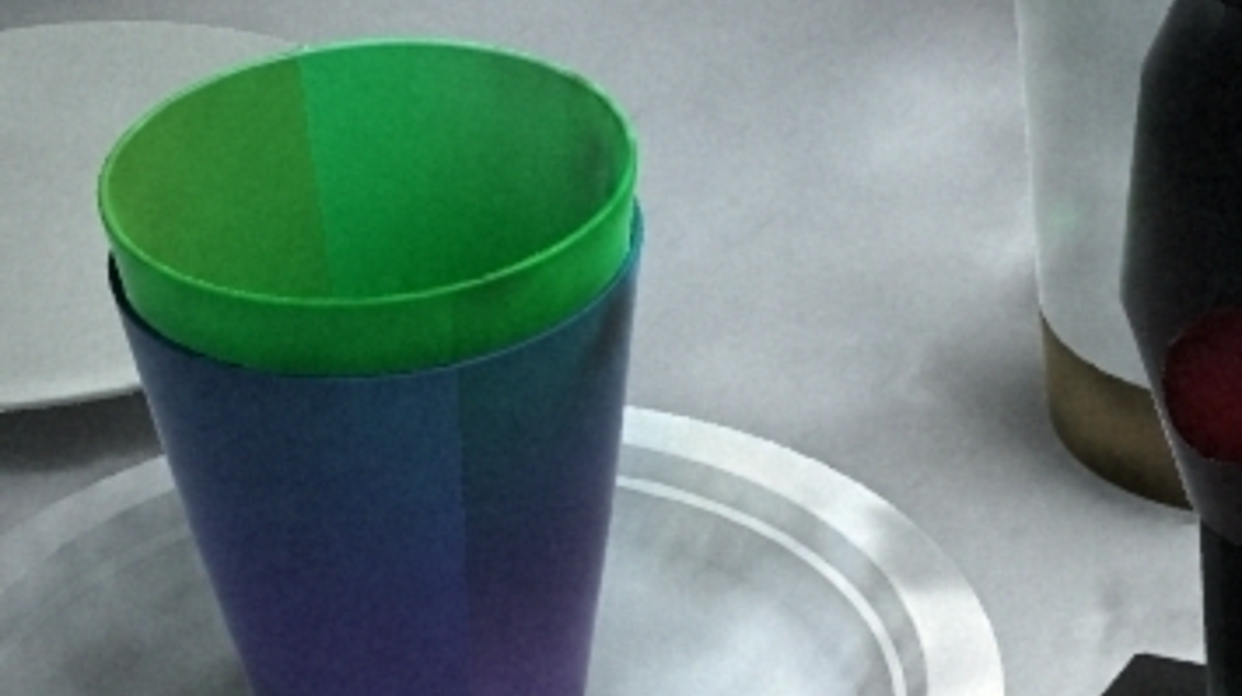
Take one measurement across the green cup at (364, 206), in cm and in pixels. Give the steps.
Physical span ≈ 7.9 cm
Edge pixels: (97, 206), (633, 206)
Span in pixels = 633 - 97 = 536 px
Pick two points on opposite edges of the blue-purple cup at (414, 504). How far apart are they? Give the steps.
Physical span ≈ 6.3 cm
Edge pixels: (188, 527), (615, 484)
Span in pixels = sqrt((615 - 188)^2 + (527 - 484)^2) = 429 px
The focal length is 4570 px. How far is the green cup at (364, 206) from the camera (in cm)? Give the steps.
Distance = focal length * physical span / span in pixels = 4570 * 7.9 / 536 = 67.4 cm
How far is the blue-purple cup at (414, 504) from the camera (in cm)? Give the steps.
Distance = focal length * physical span / span in pixels = 4570 * 6.3 / 429 = 67.1 cm
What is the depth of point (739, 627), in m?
0.73
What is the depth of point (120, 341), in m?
0.81
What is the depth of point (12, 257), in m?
0.84
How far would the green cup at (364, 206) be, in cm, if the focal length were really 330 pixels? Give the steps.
Distance = focal length * physical span / span in pixels = 330 * 7.9 / 536 = 4.9 cm
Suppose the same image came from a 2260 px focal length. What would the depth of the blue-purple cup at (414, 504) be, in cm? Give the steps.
Distance = focal length * physical span / span in pixels = 2260 * 6.3 / 429 = 33.2 cm
